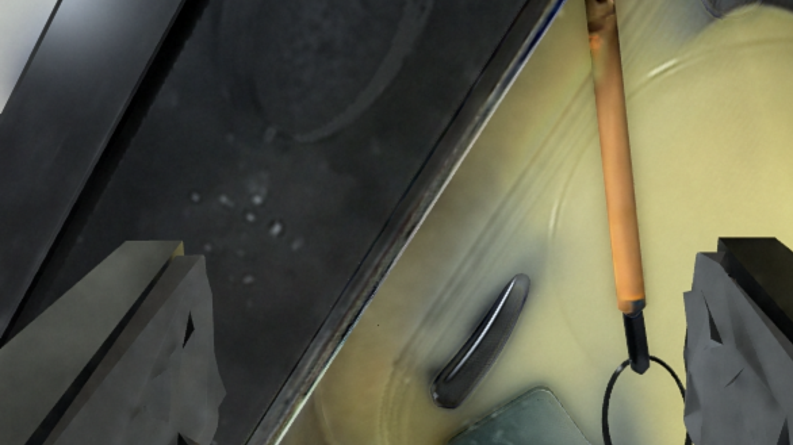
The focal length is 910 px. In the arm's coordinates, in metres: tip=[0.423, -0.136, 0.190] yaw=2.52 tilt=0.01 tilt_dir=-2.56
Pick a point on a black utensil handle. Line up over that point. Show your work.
Black utensil handle: pixel (489, 349)
Where the gripper would land: (435, 27)
Error right in the picture ≈ 0.030 m
Error up in the picture ≈ -0.189 m
Picture right, in the arm's axes = (cos(yaw), sin(yaw)) = (cos(2.52), sin(2.52)) = (-0.813, 0.582)
Picture up, in the arm's axes = (-sin(yaw), cos(yaw)) = (-0.582, -0.813)
Move = error right × picture right + error up × picture up = 0.030 × (-0.813, 0.582) + (-0.189) × (-0.582, -0.813) = (0.086, 0.171) m
Goal = tip + move = (0.423, -0.136) + (0.086, 0.171) = (0.509, 0.035) m
Distance to move = √(0.086² + 0.171²) = 0.191 m
Lined up before moving (within 0.02 m)? 0.191 ≥ 0.02, so no
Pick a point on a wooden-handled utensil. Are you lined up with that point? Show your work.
Wooden-handled utensil: pixel (619, 223)
Where the gripper would land: (435, 27)
Error right in the picture ≈ 0.096 m
Error up in the picture ≈ -0.117 m
Picture right, in the arm's axes = (cos(yaw), sin(yaw)) = (cos(2.52), sin(2.52)) = (-0.813, 0.582)
Picture up, in the arm's axes = (-sin(yaw), cos(yaw)) = (-0.582, -0.813)
Move = error right × picture right + error up × picture up = 0.096 × (-0.813, 0.582) + (-0.117) × (-0.582, -0.813) = (-0.010, 0.151) m
Goal = tip + move = (0.423, -0.136) + (-0.010, 0.151) = (0.413, 0.015) m
Distance to move = √((-0.010)² + 0.151²) = 0.151 m
Lined up (within 0.02 m)? 0.151 ≥ 0.02, so no
